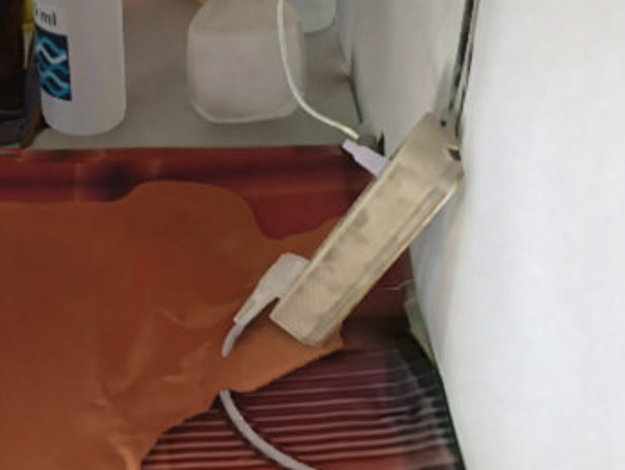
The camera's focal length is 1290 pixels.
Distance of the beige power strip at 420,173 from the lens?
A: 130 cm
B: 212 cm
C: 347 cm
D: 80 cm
D
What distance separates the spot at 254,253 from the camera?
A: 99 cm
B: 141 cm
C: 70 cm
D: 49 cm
A
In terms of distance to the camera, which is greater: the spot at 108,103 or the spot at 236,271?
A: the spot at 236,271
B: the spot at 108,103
B
